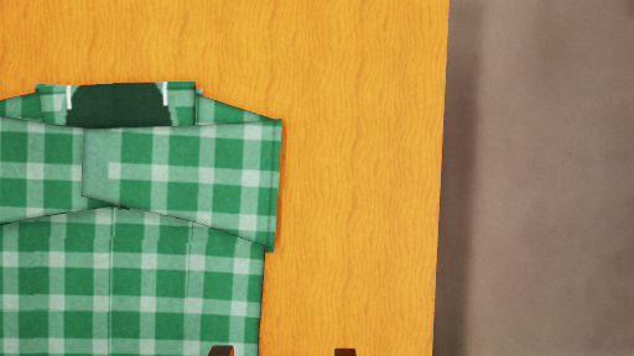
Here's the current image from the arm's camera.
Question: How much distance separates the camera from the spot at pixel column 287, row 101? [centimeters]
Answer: 42.1 centimeters

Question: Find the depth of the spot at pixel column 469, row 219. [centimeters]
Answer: 51.6 centimeters

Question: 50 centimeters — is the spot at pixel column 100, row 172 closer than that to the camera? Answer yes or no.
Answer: Yes

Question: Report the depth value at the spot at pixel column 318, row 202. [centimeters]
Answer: 42.5 centimeters

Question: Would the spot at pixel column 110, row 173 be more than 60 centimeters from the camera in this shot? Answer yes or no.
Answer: No

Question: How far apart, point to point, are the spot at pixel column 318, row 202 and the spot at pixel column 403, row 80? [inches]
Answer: 5.2 inches

